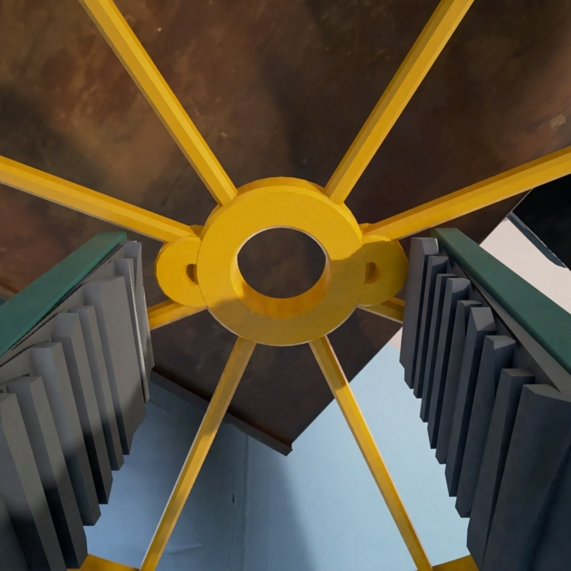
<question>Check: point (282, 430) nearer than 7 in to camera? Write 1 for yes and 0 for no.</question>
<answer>0</answer>
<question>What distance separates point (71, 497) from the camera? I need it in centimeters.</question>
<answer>about 5 cm</answer>
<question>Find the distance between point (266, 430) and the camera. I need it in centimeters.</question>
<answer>about 36 cm</answer>
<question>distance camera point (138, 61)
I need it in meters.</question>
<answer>about 0.06 m</answer>
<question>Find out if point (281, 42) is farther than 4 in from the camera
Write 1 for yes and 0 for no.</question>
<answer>1</answer>
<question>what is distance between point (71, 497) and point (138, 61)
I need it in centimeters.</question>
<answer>about 5 cm</answer>
